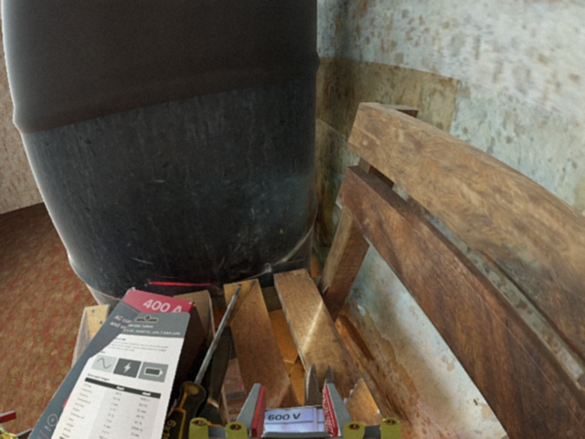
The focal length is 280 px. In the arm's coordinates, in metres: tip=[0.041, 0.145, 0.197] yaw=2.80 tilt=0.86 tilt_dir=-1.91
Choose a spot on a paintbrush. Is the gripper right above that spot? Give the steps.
Paintbrush: at (223, 347)
Going straight down, the gripper lands at: (294, 429)
Offset right in the image ≈ -0.086 m
Offset up in the image ≈ 0.099 m
Image right, in the arm's axes = (cos(yaw), sin(yaw)) = (cos(2.80), sin(2.80)) = (-0.942, 0.335)
Image up, in the arm's axes = (-sin(yaw), cos(yaw)) = (-0.335, -0.942)
Move = offset right × image right + offset up × image up = -0.086 × (-0.942, 0.335) + 0.099 × (-0.335, -0.942) = (0.048, -0.122) m
Target = tip + move = (0.041, 0.145) + (0.048, -0.122) = (0.089, 0.023) m
Length of the move = √(0.048² + (-0.122)²) = 0.131 m
Lined up (within 0.02 m)? 0.131 ≥ 0.02, so no
